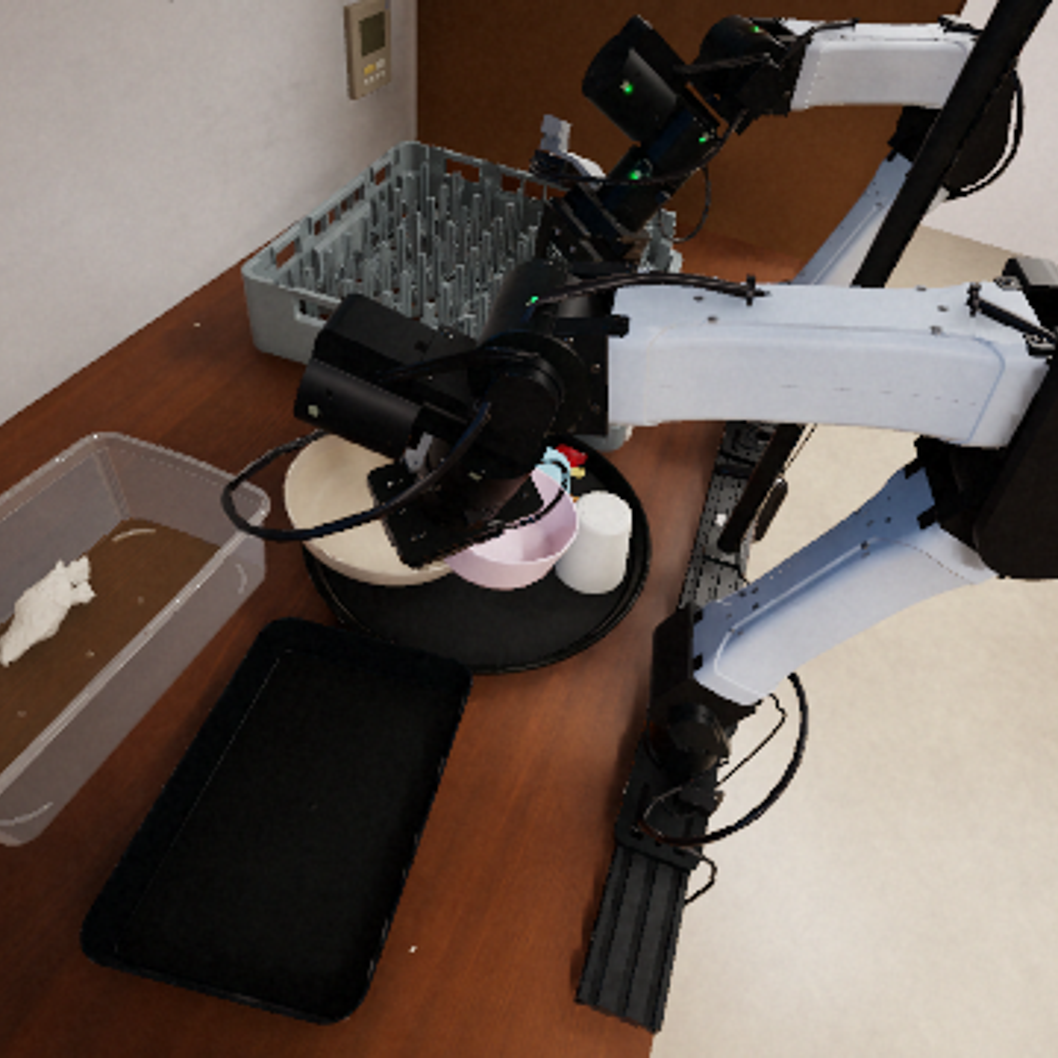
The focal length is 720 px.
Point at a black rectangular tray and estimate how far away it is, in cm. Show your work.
Pixel: (307, 862)
Edges: (170, 776), (414, 857)
Size in the image = √((414 − 170)² + (857 − 776)²) = 257 px
Actual size ≈ 18.6 cm
Distance from the camera = focal length × actual size ÷ size in the image = 720 × 18.6 ÷ 257 = 52.1 cm
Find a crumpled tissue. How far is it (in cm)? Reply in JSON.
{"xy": [27, 627], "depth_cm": 59.5}
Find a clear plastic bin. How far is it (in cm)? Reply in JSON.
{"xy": [168, 589], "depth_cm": 66.0}
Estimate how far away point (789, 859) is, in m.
1.341
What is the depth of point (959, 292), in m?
0.319
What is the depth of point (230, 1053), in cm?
45.4
